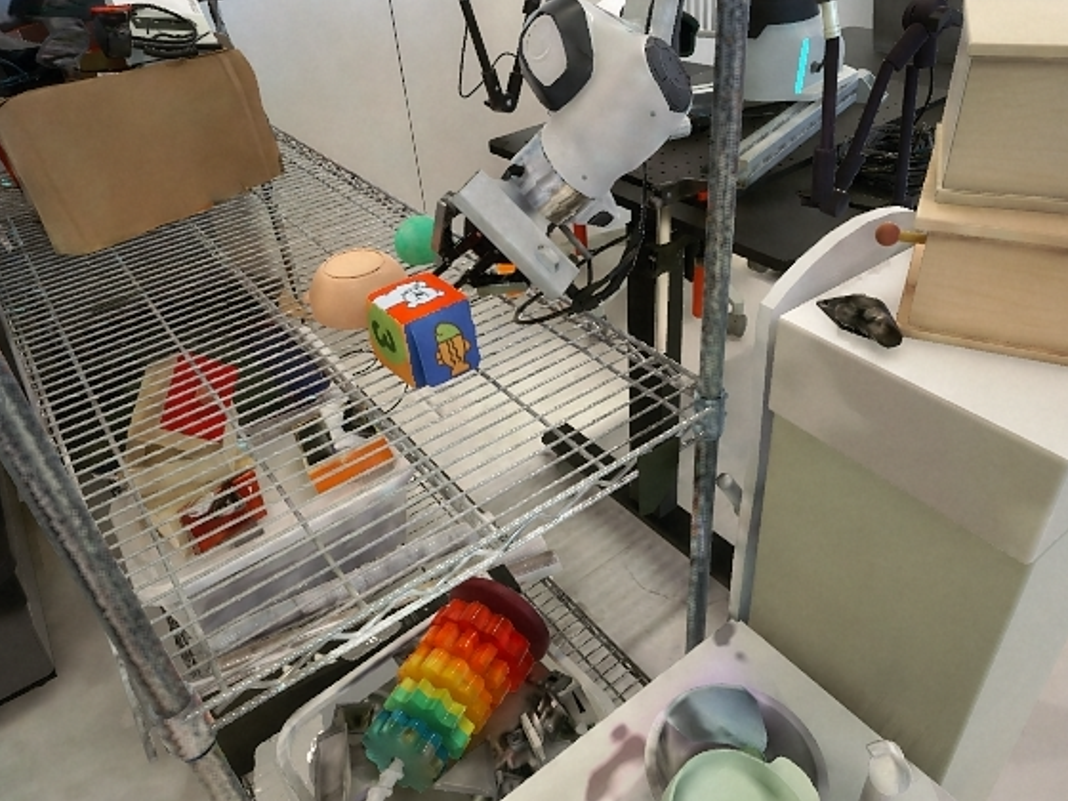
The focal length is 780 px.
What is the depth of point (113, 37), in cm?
112.2
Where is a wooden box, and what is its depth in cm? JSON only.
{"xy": [971, 256], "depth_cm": 55.5}
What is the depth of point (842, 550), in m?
0.698
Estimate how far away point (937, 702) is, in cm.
67.3
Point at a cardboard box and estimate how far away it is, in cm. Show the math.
Pixel: (166, 126)
Endpoints: (17, 181), (261, 103)
Size in the image = sqrt((261 - 17)^2 + (181 - 103)^2) = 256 px
Physical size: about 35.8 cm
Distance = focal length * physical size / size in the image = 780 * 35.8 / 256 = 109.1 cm
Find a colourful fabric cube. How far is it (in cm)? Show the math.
Pixel: (433, 328)
Endpoints: (405, 278), (440, 383)
Size in the image = sqrt((440 - 405)^2 + (383 - 278)^2) = 111 px
Physical size: about 11.8 cm
Distance = focal length * physical size / size in the image = 780 * 11.8 / 111 = 82.9 cm
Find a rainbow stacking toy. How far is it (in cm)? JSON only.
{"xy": [393, 742], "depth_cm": 86.9}
